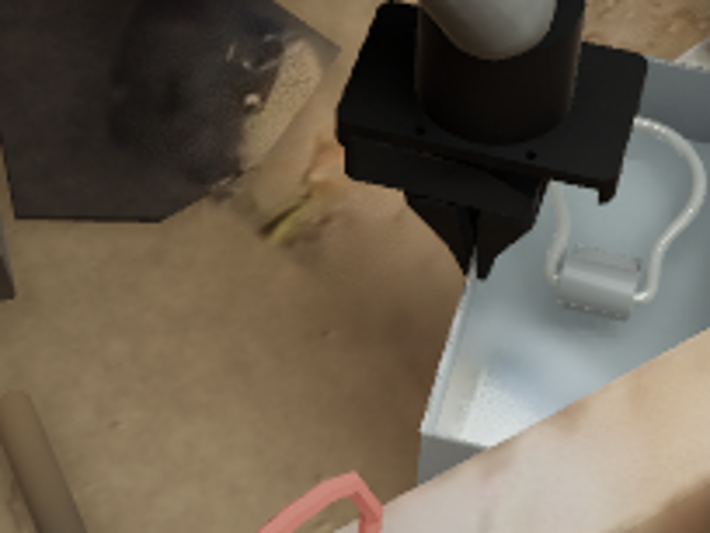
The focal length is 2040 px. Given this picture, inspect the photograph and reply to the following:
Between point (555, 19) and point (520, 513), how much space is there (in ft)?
0.845

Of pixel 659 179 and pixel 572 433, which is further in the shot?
pixel 659 179

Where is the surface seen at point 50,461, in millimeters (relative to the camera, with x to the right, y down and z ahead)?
(-132, 85, 899)

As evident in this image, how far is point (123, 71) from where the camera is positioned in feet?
3.323

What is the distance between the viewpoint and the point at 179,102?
1003 millimetres

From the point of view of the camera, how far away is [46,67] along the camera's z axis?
3.331 feet

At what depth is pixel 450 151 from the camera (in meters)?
0.709

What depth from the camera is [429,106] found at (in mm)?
711

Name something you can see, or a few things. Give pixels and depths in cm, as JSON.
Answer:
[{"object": "dark scrap sheet", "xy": [130, 95], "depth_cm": 100.6}]

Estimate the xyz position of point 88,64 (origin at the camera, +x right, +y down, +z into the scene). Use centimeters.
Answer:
(-13.1, -10.0, 101.6)

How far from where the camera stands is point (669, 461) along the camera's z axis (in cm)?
47.6

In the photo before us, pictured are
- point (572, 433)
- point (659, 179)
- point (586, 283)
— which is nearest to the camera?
point (572, 433)

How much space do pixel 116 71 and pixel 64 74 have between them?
0.026 meters

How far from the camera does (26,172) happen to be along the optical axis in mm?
986

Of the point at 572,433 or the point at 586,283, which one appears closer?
the point at 572,433

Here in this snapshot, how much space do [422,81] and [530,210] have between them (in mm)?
60

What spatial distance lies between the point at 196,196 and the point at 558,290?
246 mm

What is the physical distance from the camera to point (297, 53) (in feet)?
3.330
